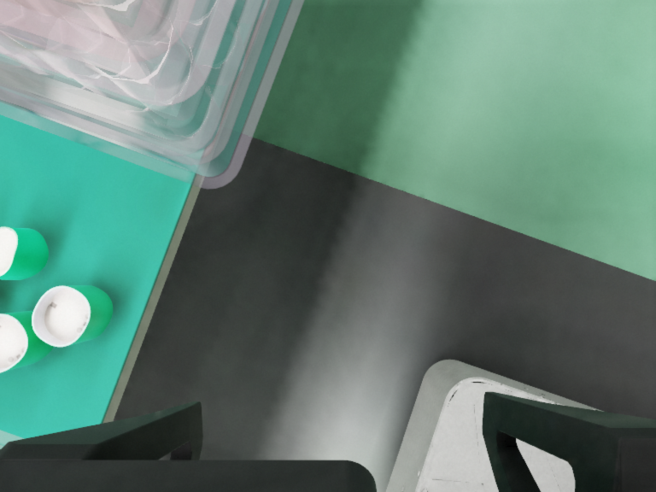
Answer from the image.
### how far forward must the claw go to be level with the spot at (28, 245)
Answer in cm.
roughly 13 cm

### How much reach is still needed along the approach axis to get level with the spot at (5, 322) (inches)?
roughly 5 in

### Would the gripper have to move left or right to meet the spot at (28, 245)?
left

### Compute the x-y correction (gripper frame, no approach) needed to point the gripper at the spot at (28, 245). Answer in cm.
16 cm to the left, 3 cm up

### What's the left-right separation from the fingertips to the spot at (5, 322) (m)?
0.17 m to the left

